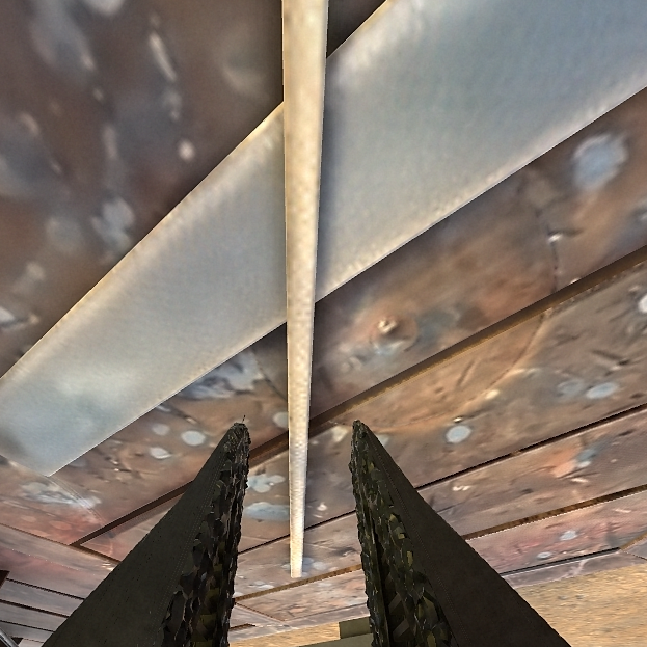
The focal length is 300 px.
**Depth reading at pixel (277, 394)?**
approx. 4.4in

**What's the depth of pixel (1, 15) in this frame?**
approx. 2.3in

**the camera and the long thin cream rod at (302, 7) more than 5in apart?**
no

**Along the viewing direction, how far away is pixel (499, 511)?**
approx. 6.8in

